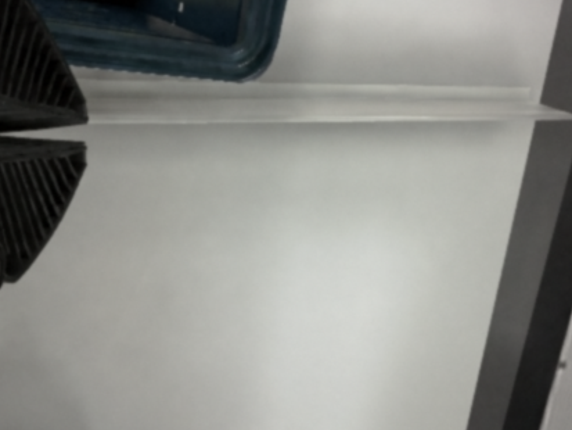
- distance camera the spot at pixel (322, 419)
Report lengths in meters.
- 0.551 metres.
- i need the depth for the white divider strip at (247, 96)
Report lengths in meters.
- 0.443 metres.
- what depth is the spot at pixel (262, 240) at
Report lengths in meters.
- 0.481 metres.
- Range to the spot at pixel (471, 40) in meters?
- 0.500 metres.
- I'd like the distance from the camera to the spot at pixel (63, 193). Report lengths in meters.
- 0.187 metres.
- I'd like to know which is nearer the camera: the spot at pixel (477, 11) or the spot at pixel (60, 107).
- The spot at pixel (60, 107).
